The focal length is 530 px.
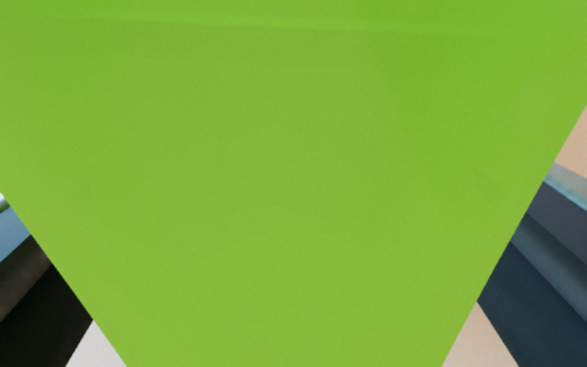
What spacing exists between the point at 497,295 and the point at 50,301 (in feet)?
0.217

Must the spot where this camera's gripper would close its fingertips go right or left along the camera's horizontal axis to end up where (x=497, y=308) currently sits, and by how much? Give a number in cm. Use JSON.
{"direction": "right", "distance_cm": 3.2}

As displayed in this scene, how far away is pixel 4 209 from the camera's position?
74 mm

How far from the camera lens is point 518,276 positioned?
0.255 feet

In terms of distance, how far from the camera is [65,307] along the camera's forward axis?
0.079 metres

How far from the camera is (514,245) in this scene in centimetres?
8.2

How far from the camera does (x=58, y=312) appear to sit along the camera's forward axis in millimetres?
77

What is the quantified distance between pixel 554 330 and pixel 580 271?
15 millimetres

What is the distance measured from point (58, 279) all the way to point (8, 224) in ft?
0.049

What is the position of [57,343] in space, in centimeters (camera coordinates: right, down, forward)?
(-3.3, 2.2, 7.3)

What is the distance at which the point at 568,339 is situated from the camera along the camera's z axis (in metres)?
0.064

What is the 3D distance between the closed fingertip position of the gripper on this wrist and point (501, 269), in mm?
42

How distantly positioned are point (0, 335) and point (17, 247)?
0.48 inches

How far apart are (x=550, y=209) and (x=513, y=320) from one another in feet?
0.057

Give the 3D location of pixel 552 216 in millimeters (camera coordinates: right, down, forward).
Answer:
(32, 4, 66)

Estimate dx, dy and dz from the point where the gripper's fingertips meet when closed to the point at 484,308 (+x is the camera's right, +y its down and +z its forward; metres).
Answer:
(0.032, 0.016, -0.021)

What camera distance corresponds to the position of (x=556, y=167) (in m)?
0.081

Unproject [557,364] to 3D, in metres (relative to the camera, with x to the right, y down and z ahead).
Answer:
(0.032, 0.022, 0.064)

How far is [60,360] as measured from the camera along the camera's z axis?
2.88 inches

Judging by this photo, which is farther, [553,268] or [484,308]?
[484,308]

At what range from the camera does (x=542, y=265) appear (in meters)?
0.069

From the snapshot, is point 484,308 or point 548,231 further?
point 484,308
